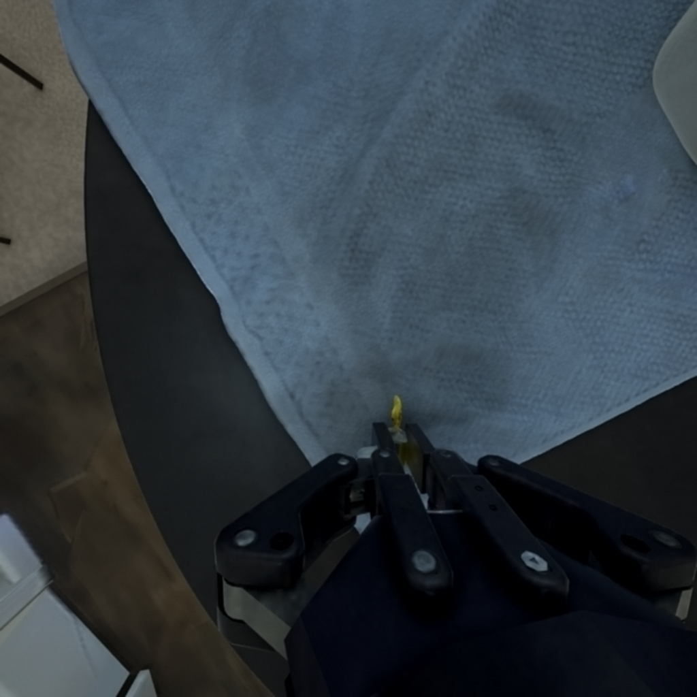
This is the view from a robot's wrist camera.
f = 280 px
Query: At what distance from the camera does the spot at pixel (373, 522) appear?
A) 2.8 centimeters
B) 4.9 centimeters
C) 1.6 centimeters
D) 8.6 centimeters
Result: D)
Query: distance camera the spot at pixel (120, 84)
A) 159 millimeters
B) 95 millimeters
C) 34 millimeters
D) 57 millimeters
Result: A)
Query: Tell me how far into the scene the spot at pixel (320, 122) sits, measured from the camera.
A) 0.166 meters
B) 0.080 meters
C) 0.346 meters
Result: A)
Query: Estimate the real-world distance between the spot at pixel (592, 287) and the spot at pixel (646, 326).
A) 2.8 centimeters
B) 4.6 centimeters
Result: B)
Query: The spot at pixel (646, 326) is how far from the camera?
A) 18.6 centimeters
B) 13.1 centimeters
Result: A)
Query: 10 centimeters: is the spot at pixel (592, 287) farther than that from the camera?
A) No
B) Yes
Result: B)
